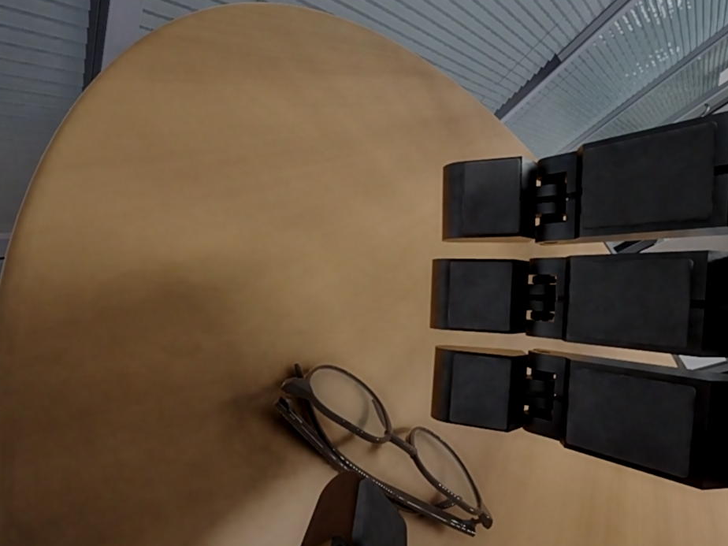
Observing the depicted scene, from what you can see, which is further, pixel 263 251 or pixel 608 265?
pixel 263 251

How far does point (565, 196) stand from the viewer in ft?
0.452

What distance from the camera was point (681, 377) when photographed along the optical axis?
102 mm

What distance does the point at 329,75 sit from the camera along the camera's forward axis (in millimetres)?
421

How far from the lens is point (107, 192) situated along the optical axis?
20.5 centimetres

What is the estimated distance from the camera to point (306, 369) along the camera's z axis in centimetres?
21.9

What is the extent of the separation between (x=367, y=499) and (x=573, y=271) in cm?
10.0

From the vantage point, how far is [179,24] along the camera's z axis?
0.310m

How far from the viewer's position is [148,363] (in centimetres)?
17.3

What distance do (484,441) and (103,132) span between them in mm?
327

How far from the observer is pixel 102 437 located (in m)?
0.149

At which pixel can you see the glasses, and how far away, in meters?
[360, 400], 0.213 meters

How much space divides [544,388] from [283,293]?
16.1 cm

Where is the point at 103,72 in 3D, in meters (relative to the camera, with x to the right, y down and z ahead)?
(-0.159, -0.121, 0.246)

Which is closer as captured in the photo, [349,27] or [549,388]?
[549,388]

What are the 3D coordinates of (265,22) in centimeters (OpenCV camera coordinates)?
(-9.6, -24.4, 39.2)

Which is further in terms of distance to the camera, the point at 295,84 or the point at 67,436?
the point at 295,84
